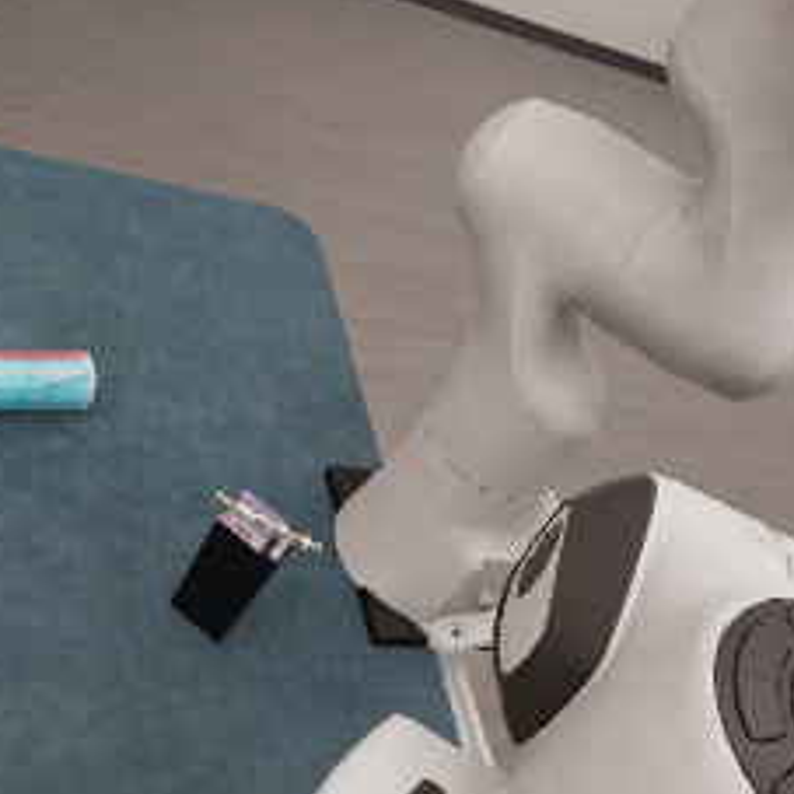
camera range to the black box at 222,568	70.3 cm
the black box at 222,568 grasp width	5.2 cm
